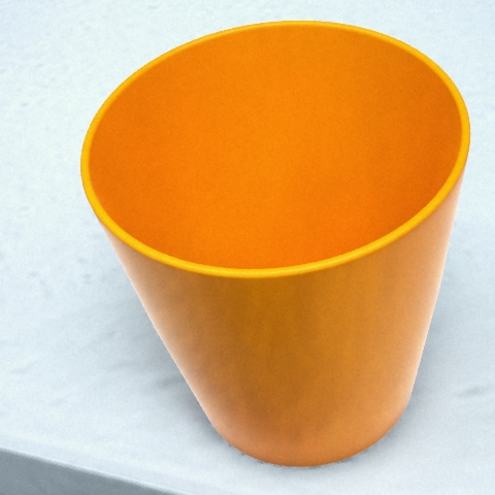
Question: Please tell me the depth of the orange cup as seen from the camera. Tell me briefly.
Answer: Depth: 0.264 m.

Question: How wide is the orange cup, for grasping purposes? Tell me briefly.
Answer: It measures about 0.069 m.

